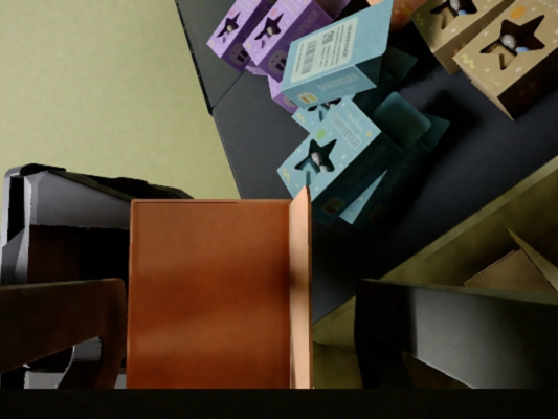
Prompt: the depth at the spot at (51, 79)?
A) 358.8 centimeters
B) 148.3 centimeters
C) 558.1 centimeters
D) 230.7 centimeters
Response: B

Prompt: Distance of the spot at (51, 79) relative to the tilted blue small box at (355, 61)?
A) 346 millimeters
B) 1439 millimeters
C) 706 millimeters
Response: B

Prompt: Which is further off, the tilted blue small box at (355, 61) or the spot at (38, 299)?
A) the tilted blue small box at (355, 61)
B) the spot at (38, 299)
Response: A

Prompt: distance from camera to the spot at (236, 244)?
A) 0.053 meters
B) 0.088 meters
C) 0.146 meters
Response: B

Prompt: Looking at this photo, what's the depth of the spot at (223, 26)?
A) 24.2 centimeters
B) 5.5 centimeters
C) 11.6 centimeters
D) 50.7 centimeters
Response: D

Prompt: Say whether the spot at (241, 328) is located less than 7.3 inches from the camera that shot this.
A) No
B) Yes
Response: B

